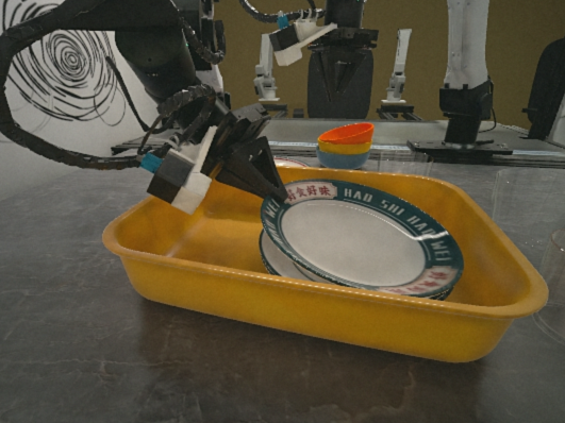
Operator: Which is further off, the yellowish bowl seen at (347, 150) or the plate seen at (350, 235)?
Robot: yellowish bowl
Operator: Which is further off, the point at (122, 378) or the point at (463, 291)?
Robot: point at (463, 291)
Operator: Which is further off, the point at (447, 368) or the point at (128, 128)?
Robot: point at (128, 128)
